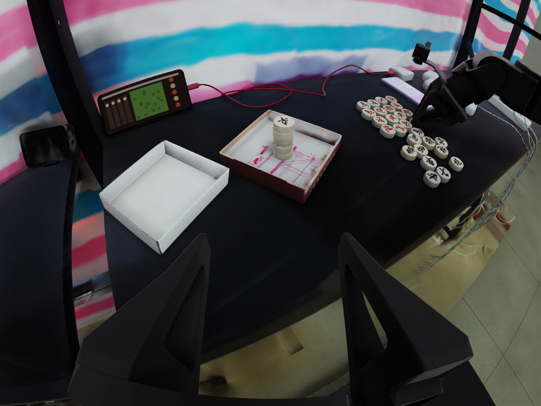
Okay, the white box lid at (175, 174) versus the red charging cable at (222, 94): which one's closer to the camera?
The white box lid
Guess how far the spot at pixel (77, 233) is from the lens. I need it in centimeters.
53.3 cm
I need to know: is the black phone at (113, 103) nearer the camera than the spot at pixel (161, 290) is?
Nope
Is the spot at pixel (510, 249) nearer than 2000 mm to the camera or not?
Yep
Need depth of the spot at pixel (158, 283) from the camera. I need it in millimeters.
80 mm
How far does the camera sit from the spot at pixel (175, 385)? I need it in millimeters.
71 mm
